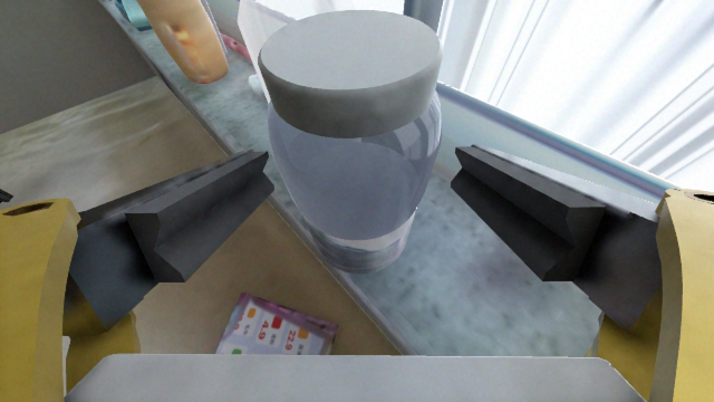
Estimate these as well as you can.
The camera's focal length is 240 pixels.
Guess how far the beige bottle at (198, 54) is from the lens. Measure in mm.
277 mm
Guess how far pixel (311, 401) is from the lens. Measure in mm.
18 mm
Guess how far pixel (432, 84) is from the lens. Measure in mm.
69 mm
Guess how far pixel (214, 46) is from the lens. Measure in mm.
287 mm
